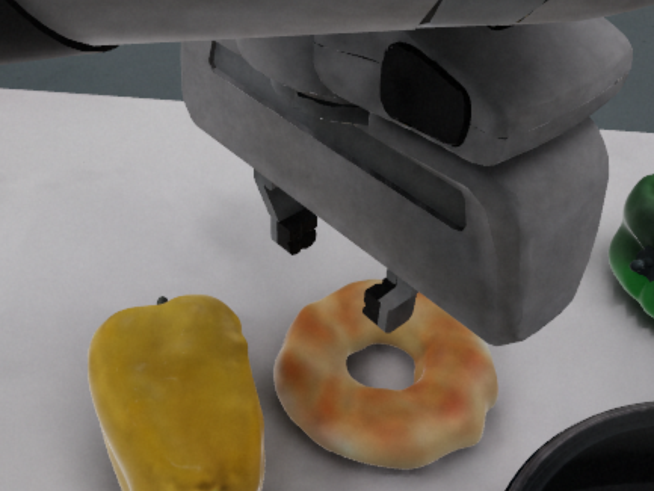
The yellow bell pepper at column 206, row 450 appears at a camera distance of 10.5 inches.
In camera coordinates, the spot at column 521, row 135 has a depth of 7.6 inches.
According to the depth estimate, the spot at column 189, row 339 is 11.3 inches from the camera.
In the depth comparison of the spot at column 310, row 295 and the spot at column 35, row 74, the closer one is the spot at column 310, row 295.
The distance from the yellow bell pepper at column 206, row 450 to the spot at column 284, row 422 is 3.1 inches.
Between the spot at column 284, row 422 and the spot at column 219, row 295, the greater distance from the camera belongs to the spot at column 219, row 295.
